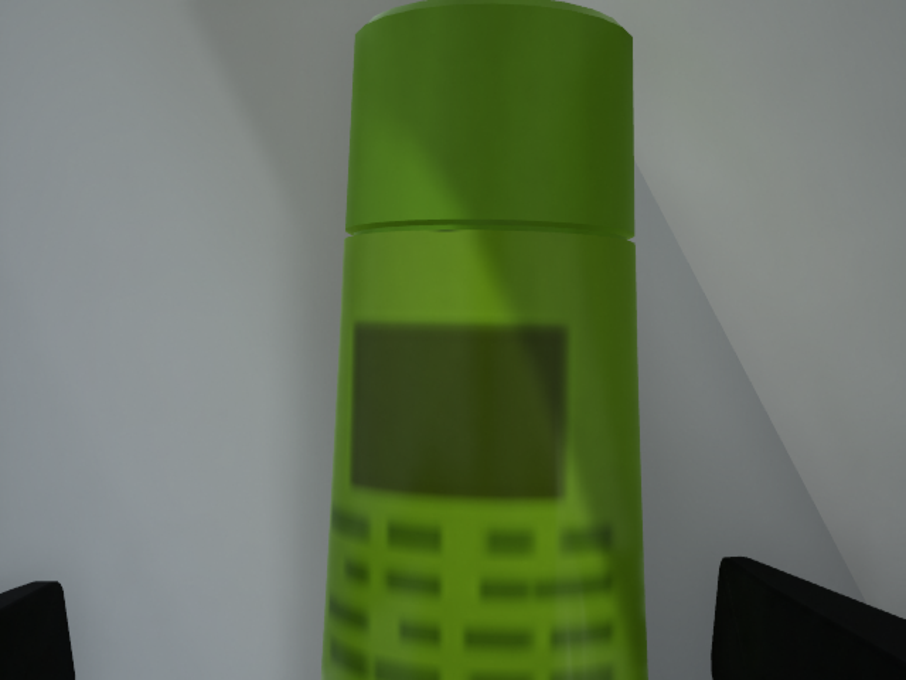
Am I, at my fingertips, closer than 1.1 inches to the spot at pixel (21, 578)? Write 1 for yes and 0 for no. 0
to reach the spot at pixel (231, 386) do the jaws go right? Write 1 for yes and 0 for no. 0
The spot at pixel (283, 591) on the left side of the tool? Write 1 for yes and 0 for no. 1
